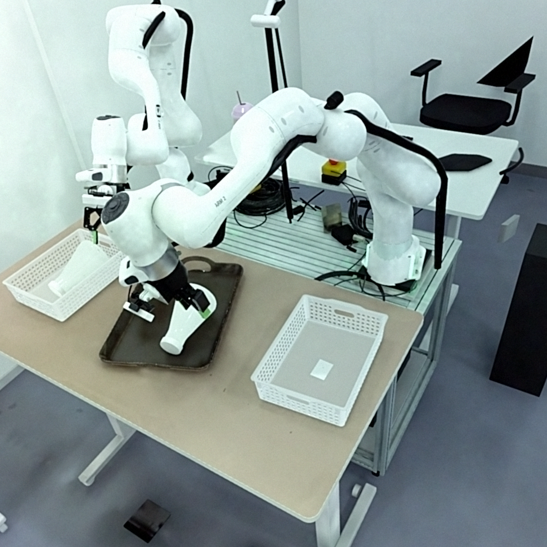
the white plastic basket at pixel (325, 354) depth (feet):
4.0
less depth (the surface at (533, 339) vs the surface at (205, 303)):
surface at (205, 303)
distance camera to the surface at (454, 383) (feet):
7.3
